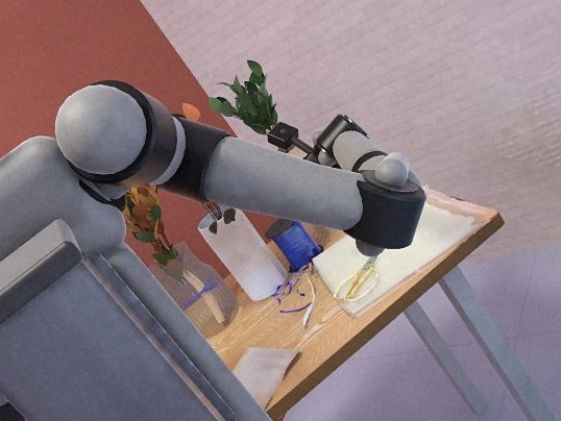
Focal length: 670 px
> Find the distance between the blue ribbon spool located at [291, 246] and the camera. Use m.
1.41 m
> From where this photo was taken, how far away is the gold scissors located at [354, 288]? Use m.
1.22 m
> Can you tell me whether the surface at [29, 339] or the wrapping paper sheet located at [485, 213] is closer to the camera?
the surface at [29, 339]
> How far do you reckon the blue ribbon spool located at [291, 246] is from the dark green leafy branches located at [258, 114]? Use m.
0.30 m
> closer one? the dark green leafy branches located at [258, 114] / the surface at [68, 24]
the dark green leafy branches located at [258, 114]
